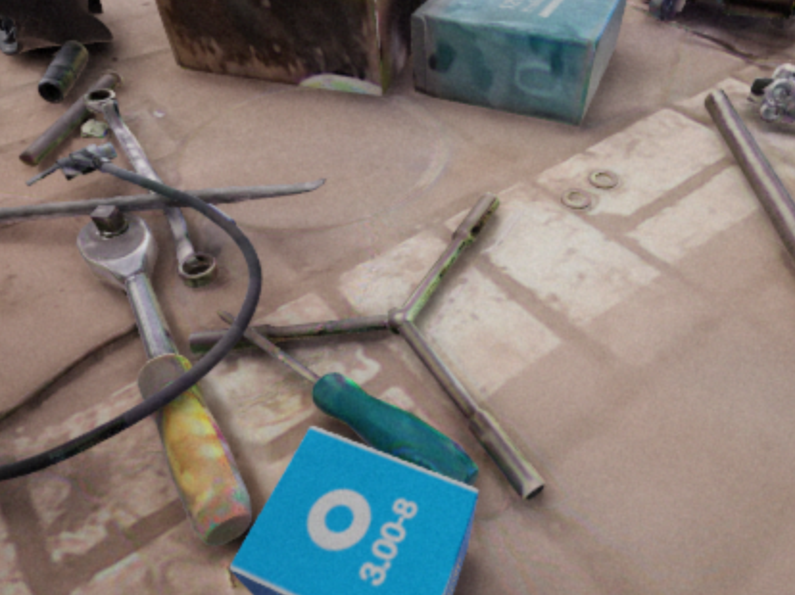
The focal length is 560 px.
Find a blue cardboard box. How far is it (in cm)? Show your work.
Position in the image: (367, 549)
Edges: (260, 514), (454, 589)
Apparent span = sqrt((454 - 260)^2 + (589 - 514)^2) = 208 px
Real span: about 7.7 cm
Depth = focal length * real span / apparent span = 560 * 7.7 / 208 = 20.7 cm
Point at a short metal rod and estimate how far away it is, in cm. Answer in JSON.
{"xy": [79, 114], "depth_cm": 49.1}
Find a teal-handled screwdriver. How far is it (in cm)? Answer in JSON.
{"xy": [346, 400], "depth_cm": 29.4}
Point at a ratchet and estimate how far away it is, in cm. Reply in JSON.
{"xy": [210, 513], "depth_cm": 25.0}
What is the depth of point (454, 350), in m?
0.348
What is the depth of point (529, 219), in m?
0.430
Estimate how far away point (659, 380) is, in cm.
33.7
